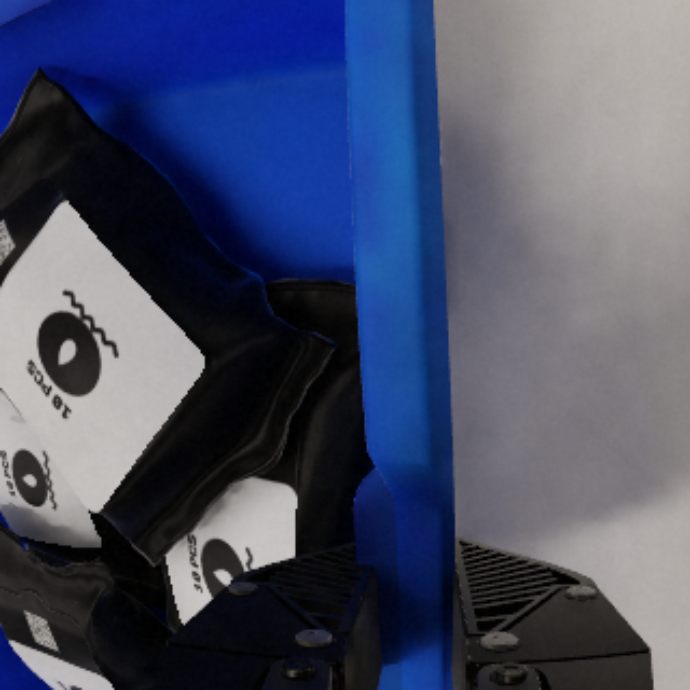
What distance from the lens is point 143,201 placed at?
0.535 feet

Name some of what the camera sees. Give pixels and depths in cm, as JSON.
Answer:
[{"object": "black packet", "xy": [93, 371], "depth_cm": 14.4}]

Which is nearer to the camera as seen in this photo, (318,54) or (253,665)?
(253,665)

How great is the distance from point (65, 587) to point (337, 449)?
11.3 centimetres

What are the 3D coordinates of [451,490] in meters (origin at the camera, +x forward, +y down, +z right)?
(0.105, 0.026, 0.019)

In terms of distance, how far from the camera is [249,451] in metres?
0.15

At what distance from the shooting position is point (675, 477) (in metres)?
0.15

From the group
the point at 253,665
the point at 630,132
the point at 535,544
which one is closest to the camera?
the point at 253,665

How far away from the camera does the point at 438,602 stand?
0.356ft

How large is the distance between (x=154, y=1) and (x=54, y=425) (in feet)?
0.37

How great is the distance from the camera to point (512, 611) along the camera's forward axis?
0.09m

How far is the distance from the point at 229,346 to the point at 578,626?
0.323 feet

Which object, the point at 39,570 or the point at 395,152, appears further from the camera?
the point at 39,570

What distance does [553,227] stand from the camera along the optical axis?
15.3 cm

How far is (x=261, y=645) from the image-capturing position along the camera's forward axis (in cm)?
7.3

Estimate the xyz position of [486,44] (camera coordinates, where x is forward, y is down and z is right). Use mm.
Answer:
(151, -84, 37)

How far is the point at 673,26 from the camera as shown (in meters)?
0.13

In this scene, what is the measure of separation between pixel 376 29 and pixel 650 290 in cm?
10.4
